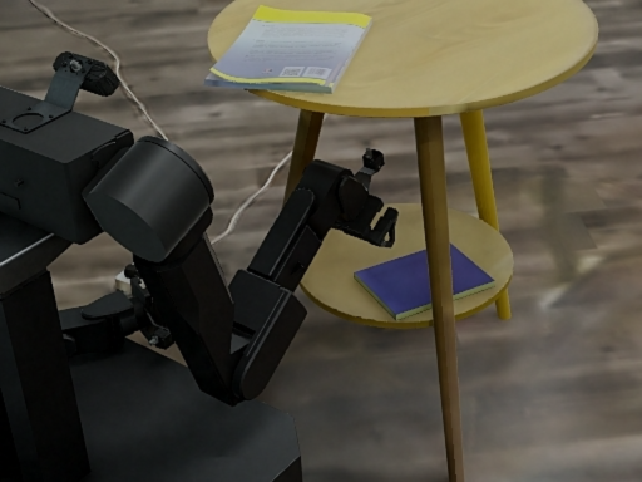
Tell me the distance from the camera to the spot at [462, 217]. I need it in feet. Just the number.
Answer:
7.2
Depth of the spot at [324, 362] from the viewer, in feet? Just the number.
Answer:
7.5
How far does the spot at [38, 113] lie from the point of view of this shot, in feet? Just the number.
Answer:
5.0
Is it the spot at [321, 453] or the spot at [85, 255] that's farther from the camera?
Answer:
spot at [85, 255]
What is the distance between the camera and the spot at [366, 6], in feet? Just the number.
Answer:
6.3
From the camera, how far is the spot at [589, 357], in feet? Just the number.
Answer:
7.4
